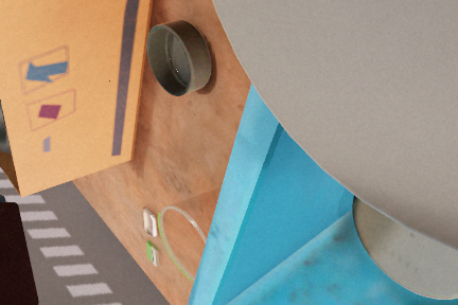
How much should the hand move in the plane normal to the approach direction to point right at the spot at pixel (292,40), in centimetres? 0.4 centimetres right, then 4.0 centimetres up.
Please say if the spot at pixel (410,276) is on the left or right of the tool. Right.
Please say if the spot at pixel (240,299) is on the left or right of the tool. Left.
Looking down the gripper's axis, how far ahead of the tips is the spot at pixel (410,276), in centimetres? 18.2 centimetres.
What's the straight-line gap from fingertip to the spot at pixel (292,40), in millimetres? 40 millimetres.
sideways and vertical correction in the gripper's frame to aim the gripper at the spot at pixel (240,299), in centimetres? 2.1 centimetres left, then 16.2 centimetres down.
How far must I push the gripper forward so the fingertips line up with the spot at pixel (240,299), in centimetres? 19.3 centimetres.
